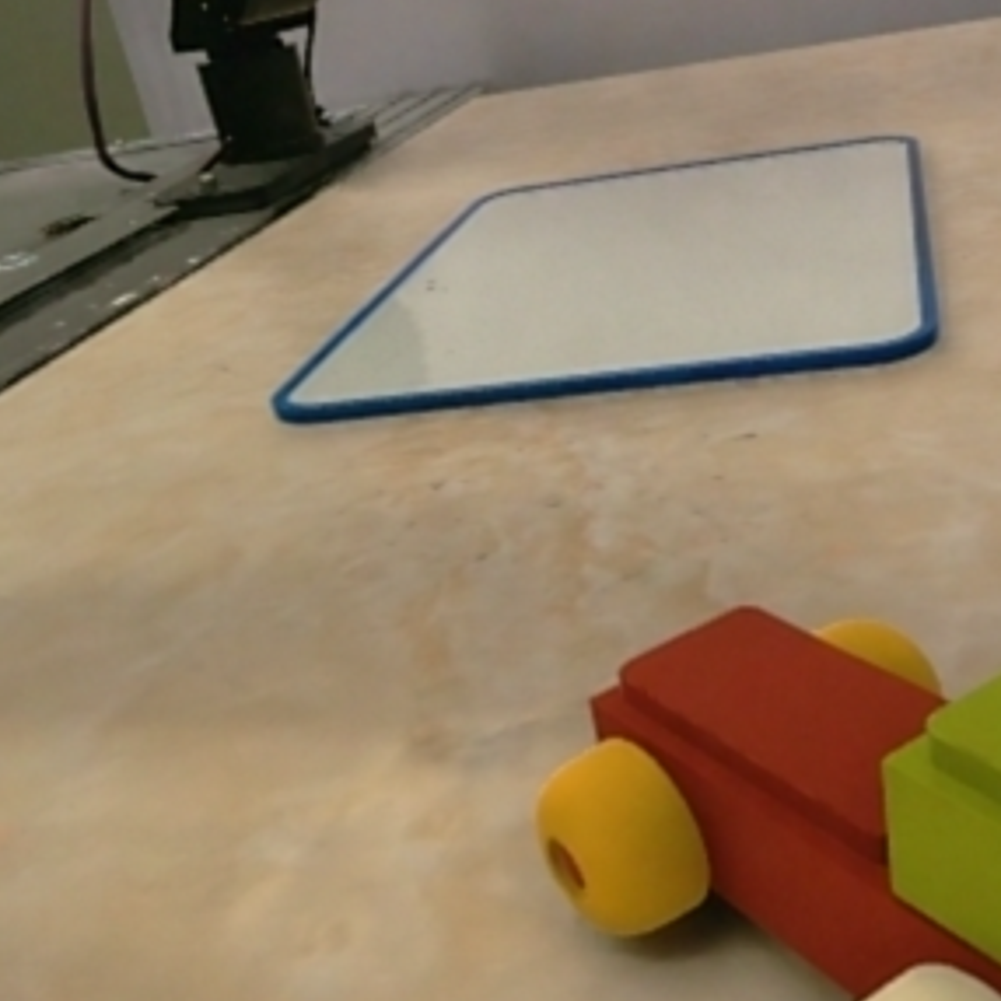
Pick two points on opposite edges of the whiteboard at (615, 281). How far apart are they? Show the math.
Actual size ≈ 21.5 cm
Edges: (357, 313), (930, 244)
Apparent size = √((930 − 357)² + (313 − 244)²) = 577 px
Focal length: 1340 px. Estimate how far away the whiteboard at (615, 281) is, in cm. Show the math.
Distance = focal length × actual size ÷ apparent size = 1340 × 21.5 ÷ 577 = 49.9 cm
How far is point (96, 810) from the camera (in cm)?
25.1
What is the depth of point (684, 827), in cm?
18.4
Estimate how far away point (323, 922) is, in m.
0.21
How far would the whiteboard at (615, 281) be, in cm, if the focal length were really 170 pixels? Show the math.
Distance = focal length × actual size ÷ apparent size = 170 × 21.5 ÷ 577 = 6.3 cm
